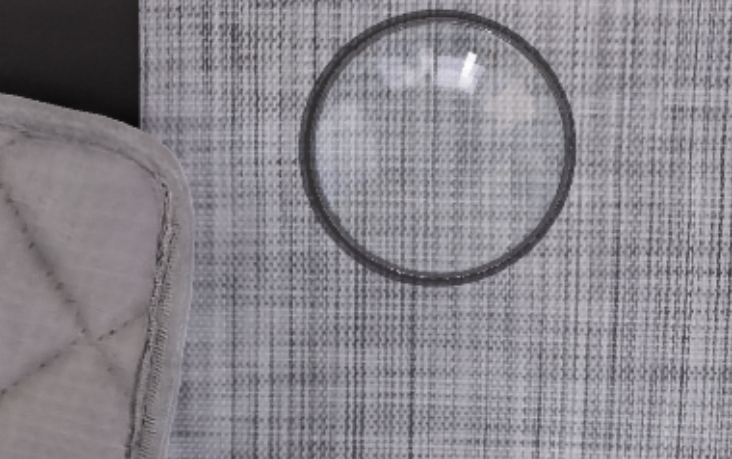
* **3D dist the clear stemless glass located at (455, 105) to the spot at pixel (74, 222):** 15.2cm
* **the clear stemless glass located at (455, 105) z distance from camera:** 35.9cm
* **the spot at pixel (74, 222) z-depth:** 26.2cm
* **line length the spot at pixel (729, 209) to the spot at pixel (207, 182):** 19.4cm
* **depth gap the spot at pixel (209, 60) vs the spot at pixel (72, 365):** 10.9cm
* **the spot at pixel (659, 253) depth value:** 36.7cm
